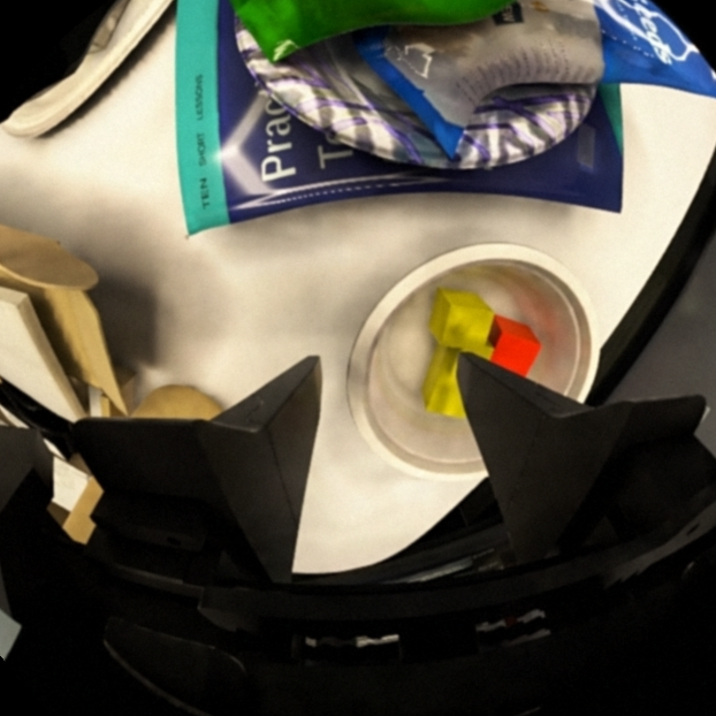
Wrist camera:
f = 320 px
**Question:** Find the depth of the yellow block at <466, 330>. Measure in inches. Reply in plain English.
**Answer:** Somewhere near 7.1 inches.

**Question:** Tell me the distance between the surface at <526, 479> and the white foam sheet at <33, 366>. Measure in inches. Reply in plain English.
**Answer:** They're about 10.2 inches apart.

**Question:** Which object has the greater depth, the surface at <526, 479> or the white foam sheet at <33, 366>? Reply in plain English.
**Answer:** My answer is the white foam sheet at <33, 366>.

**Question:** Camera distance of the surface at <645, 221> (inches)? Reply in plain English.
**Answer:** Somewhere near 6.8 inches.

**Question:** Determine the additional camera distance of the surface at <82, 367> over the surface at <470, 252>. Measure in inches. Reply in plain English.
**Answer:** Roughly 1.3 inches farther from the camera.

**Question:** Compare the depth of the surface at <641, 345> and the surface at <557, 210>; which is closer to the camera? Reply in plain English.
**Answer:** The surface at <557, 210>, by the look of it.

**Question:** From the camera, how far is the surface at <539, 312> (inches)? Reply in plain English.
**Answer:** Roughly 7.5 inches.

